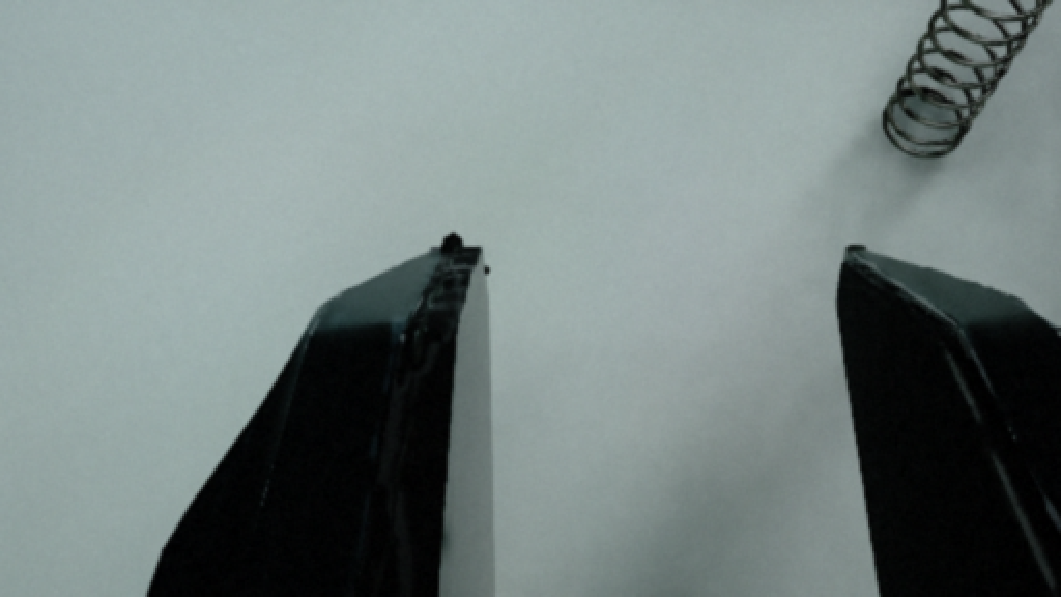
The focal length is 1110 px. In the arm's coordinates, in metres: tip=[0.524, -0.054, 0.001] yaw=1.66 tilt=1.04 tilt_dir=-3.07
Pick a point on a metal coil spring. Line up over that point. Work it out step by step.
Metal coil spring: at (1045, 5)
Spot straight below the gripper: (601, 496)
Error right in the picture ~ 0.068 m
Error up in the picture ~ 0.067 m
Picture right, in the arm's axes = (cos(yaw), sin(yaw)) = (cos(1.66), sin(1.66)) = (-0.089, 0.996)
Picture up, in the arm's axes = (-sin(yaw), cos(yaw)) = (-0.996, -0.089)
Move = error right * picture right + error up * picture up = 0.068 * (-0.089, 0.996) + 0.067 * (-0.996, -0.089) = (-0.073, 0.062) m
Target = tip + move = (0.524, -0.054) + (-0.073, 0.062) = (0.451, 0.008) m
Length of the move = sqrt((-0.073)**2 + 0.062**2) = 0.096 m
Lined up before moving (within 0.02 m)? 0.096 >= 0.02, so no
